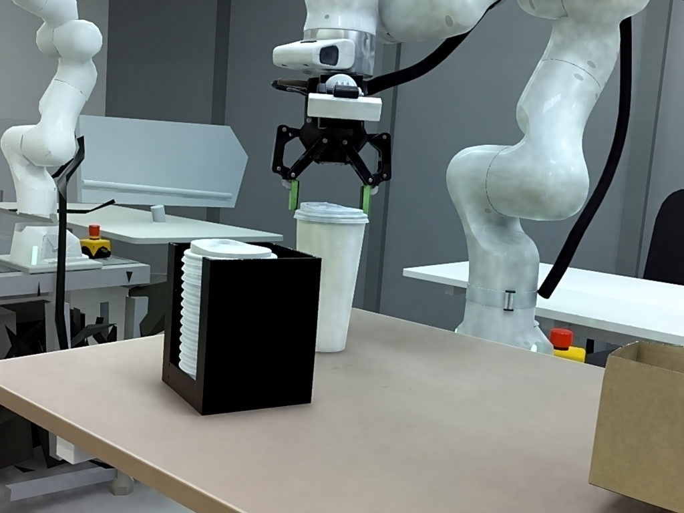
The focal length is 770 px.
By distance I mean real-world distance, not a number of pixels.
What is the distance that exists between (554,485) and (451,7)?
54.1 centimetres

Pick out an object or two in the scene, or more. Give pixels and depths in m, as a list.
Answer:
- white cup lid [321, 208]: 0.942 m

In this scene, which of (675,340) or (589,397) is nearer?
(589,397)

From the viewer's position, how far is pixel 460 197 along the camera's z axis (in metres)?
1.25

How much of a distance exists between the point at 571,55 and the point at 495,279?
0.37 meters

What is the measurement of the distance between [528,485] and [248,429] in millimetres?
236

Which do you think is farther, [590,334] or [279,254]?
[590,334]

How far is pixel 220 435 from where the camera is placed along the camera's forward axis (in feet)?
2.12

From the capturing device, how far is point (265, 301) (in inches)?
27.59

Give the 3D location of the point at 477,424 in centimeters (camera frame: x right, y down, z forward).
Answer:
(12.6, 15.7, 71.9)

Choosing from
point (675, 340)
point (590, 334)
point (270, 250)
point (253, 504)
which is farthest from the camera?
point (590, 334)

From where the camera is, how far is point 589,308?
163.1 cm

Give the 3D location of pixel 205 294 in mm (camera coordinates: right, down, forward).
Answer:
(-120, 34, 679)

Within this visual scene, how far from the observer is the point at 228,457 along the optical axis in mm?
602

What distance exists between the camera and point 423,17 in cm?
89.8

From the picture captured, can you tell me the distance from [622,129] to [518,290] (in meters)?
0.34

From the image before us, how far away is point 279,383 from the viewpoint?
28.41 inches

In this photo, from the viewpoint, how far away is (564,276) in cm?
228.1
